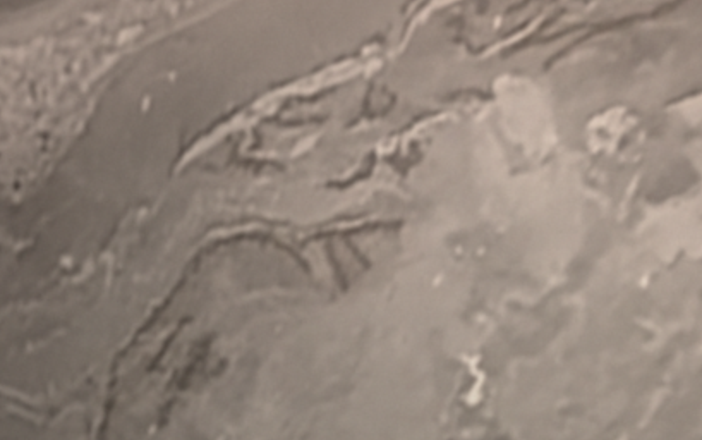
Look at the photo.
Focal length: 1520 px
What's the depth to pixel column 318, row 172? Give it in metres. about 0.268 metres
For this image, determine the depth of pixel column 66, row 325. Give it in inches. about 10.6 inches
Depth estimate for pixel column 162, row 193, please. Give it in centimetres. about 27.3 centimetres
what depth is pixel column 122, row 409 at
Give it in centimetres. about 26.0 centimetres
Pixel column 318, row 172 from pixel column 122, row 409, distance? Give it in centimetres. about 5.3 centimetres
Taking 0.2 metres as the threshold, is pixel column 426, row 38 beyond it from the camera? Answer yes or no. yes
